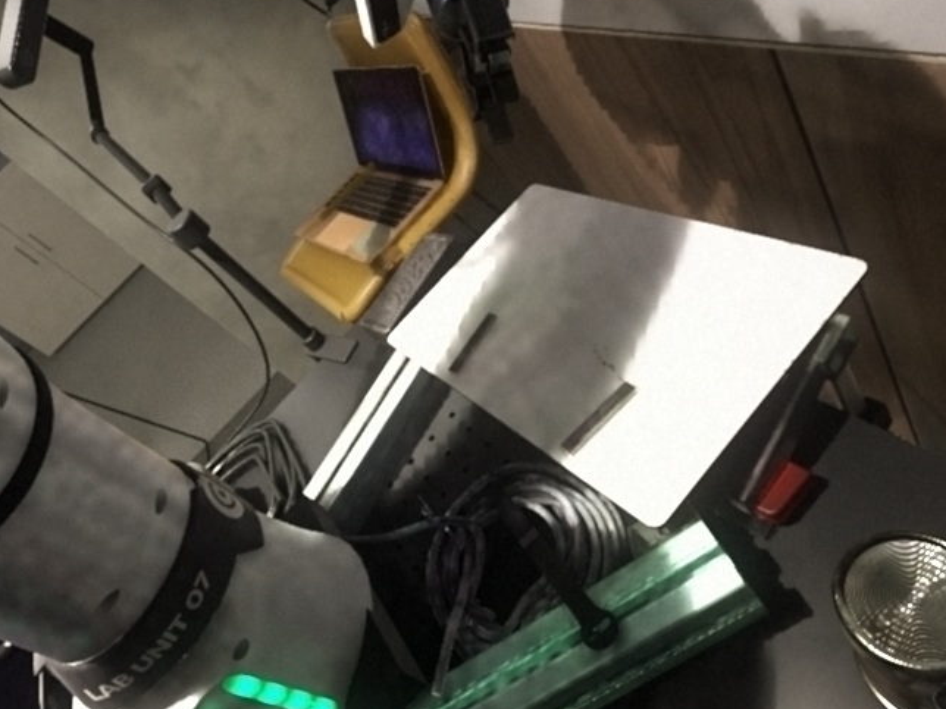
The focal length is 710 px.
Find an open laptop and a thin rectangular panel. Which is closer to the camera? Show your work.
Open laptop: pixel (388, 112), depth ≈ 131.2 cm
Thin rectangular panel: pixel (654, 307), depth ≈ 47.5 cm
Depths: 47.5 < 131.2
Closer to the camera: thin rectangular panel
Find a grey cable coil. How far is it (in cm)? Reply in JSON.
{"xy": [459, 606], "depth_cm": 42.4}
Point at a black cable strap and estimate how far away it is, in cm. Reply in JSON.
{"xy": [569, 589], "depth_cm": 39.1}
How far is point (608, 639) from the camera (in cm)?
36.0
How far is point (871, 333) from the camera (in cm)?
105.0
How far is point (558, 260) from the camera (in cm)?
56.2
